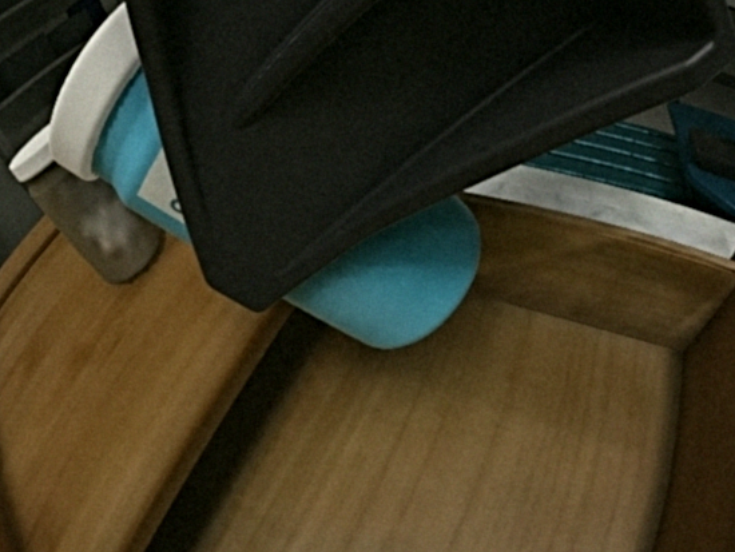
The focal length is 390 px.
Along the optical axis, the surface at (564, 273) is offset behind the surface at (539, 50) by 156 mm.
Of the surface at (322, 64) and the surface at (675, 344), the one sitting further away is the surface at (675, 344).
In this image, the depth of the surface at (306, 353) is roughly 245 mm.
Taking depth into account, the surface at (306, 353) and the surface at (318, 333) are 16 mm apart.
